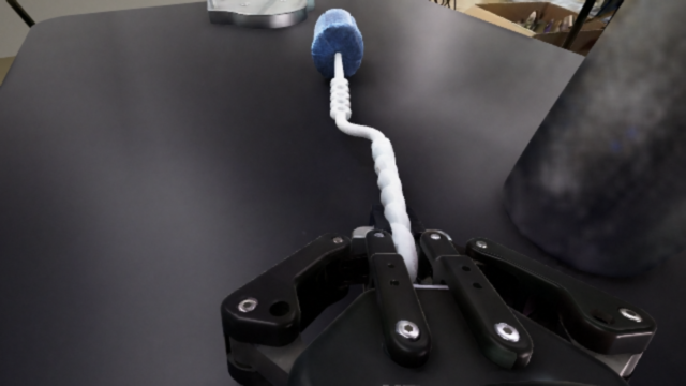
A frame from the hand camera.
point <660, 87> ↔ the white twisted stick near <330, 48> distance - 26 cm.
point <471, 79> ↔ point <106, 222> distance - 38 cm.
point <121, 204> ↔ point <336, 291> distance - 17 cm.
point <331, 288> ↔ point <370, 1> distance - 64 cm.
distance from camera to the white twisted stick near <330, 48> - 30 cm.
